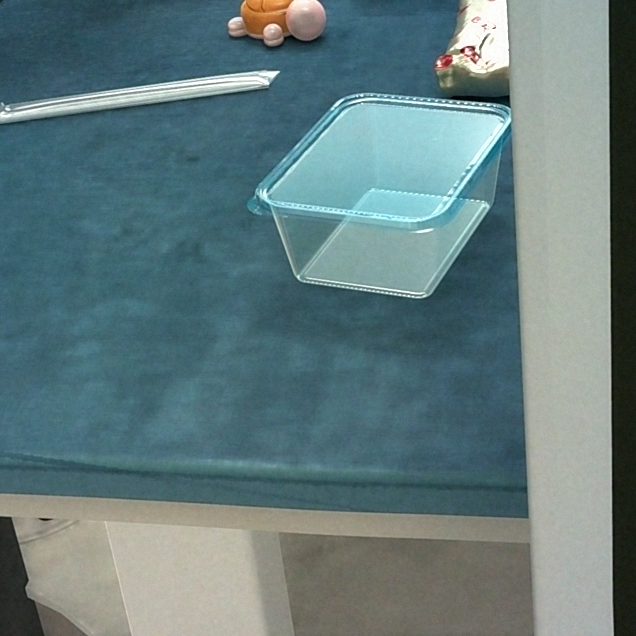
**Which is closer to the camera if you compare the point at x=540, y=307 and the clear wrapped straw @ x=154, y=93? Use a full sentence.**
In this photo, of the point at x=540, y=307 and the clear wrapped straw @ x=154, y=93, the one closer to the camera is the point at x=540, y=307.

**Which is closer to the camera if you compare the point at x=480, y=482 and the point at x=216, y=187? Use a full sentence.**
In this photo, of the point at x=480, y=482 and the point at x=216, y=187, the one closer to the camera is the point at x=480, y=482.

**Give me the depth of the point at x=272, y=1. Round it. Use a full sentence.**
From the viewpoint of this photo, the point at x=272, y=1 is 113 cm away.

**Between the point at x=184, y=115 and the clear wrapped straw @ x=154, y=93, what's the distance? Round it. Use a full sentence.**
The point at x=184, y=115 and the clear wrapped straw @ x=154, y=93 are 3 cm apart.

